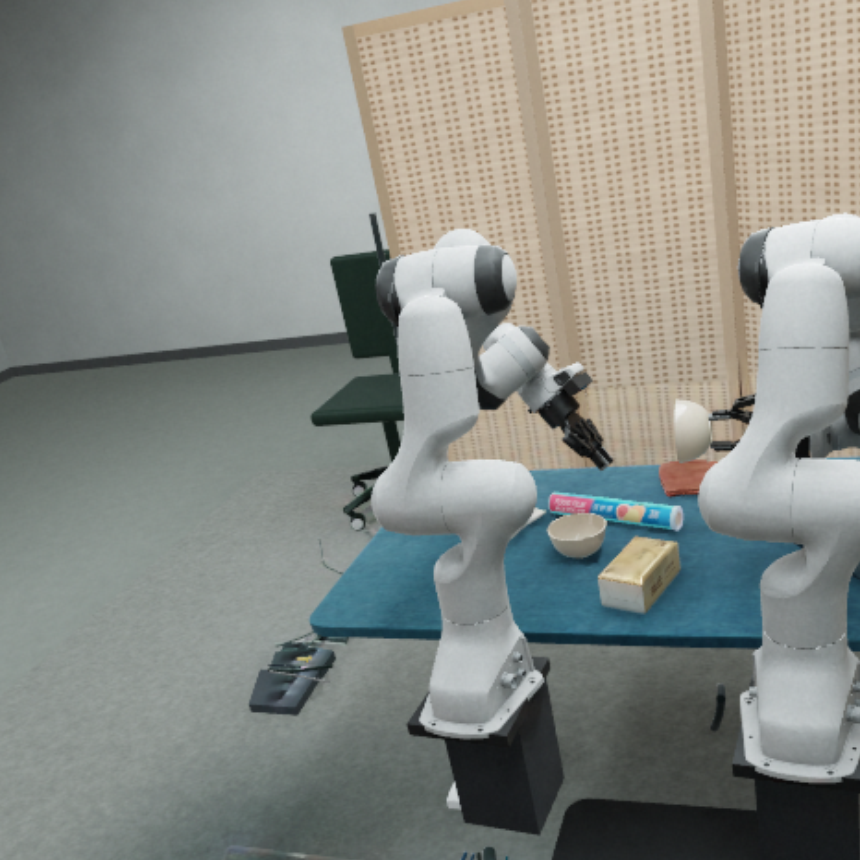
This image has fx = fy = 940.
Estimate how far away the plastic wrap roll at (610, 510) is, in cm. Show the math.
Actual span: about 30.1 cm
Opposite edges: (548, 503), (682, 519)
Span in pixels = sqrt((682 - 548)^2 + (519 - 503)^2) = 135 px
Depth = focal length * actual span / span in pixels = 940 * 30.1 / 135 = 209.6 cm
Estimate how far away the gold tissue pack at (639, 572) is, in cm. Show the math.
Actual span: about 17.0 cm
Opposite edges: (611, 608), (666, 540)
Span in pixels = sqrt((666 - 611)^2 + (608 - 540)^2) = 87 px
Depth = focal length * actual span / span in pixels = 940 * 17.0 / 87 = 183.7 cm
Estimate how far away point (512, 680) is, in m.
1.470
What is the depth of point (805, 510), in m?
1.167
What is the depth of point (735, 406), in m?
1.683
